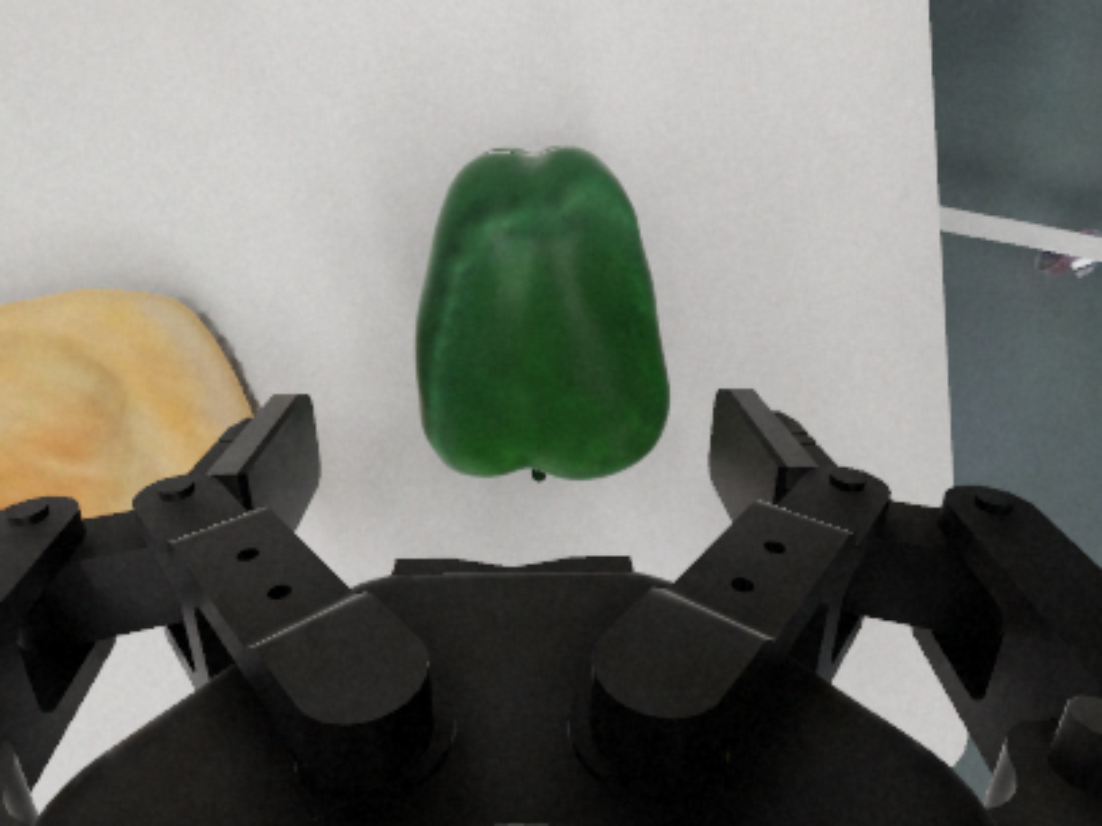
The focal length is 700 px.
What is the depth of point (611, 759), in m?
0.060
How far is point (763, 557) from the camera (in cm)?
8.0
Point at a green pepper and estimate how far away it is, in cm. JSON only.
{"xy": [519, 236], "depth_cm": 17.2}
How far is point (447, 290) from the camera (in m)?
0.177
